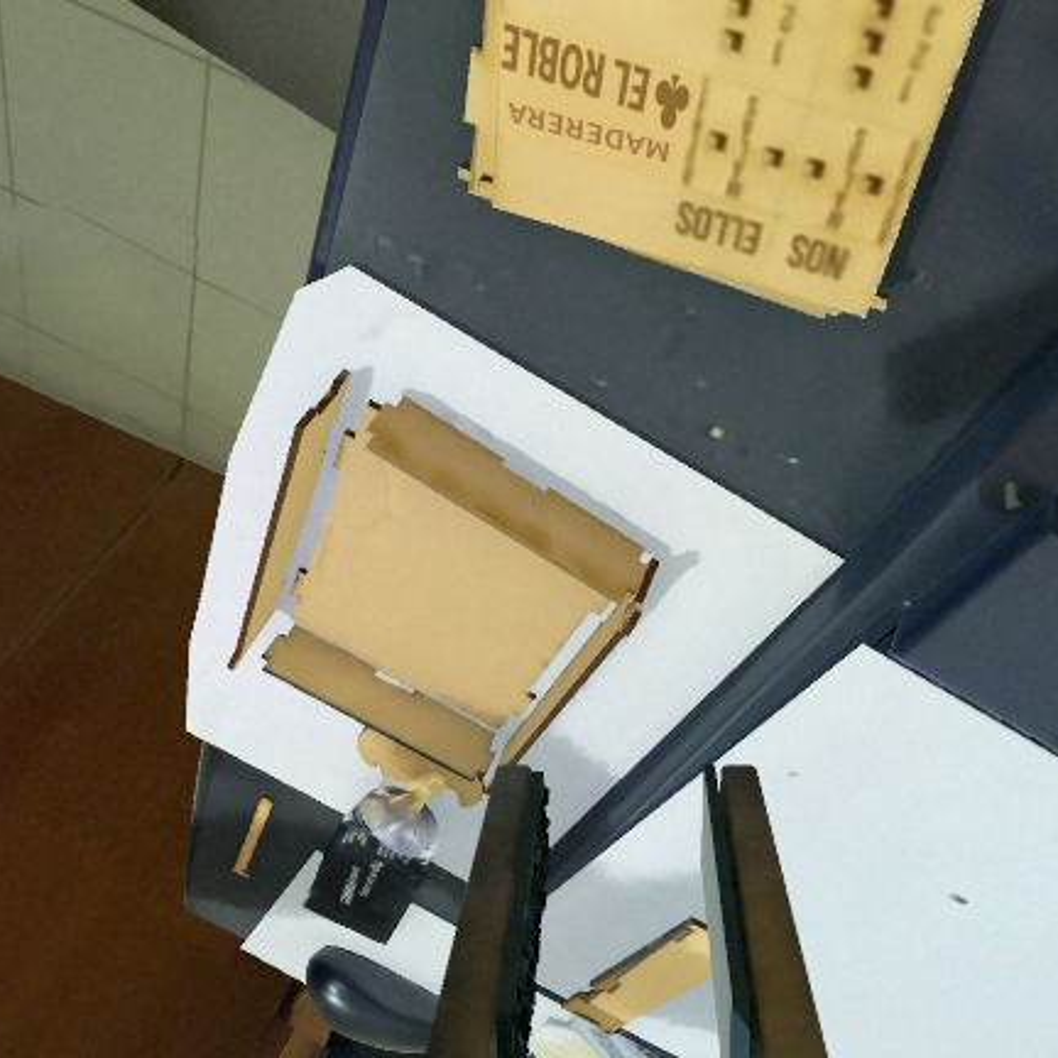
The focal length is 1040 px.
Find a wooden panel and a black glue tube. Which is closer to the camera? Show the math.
Wooden panel: pixel (486, 72), depth ≈ 20.4 cm
Black glue tube: pixel (395, 826), depth ≈ 42.2 cm
Depths: 20.4 < 42.2
Closer to the camera: wooden panel
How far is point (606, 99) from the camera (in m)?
0.197
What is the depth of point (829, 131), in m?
0.188
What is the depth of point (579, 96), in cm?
19.8
